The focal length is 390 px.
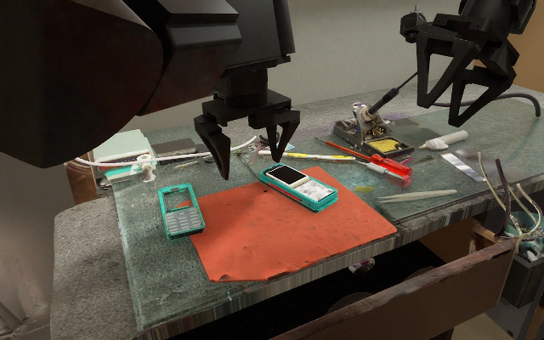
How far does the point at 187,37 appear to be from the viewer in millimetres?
240

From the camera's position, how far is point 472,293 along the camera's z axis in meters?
0.543

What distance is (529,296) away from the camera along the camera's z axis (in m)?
0.606

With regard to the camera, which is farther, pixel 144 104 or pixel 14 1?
pixel 144 104

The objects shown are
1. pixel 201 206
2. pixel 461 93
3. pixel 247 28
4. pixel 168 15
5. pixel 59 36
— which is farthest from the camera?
pixel 201 206

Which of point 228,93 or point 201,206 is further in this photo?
point 201,206

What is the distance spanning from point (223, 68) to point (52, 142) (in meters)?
0.139

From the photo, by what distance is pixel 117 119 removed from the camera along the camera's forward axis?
0.789 feet

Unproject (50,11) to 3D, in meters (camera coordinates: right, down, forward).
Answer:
(-0.082, -0.059, 0.145)

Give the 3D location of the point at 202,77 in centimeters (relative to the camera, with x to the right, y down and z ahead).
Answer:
(-5.1, -6.8, 28.8)

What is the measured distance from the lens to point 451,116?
50.0 centimetres

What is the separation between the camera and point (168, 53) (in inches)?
9.17

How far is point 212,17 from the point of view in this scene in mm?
262

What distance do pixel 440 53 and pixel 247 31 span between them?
22.6 cm

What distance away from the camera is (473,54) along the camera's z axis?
401mm

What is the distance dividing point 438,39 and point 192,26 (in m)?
0.289

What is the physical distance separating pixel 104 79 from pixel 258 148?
0.554 meters
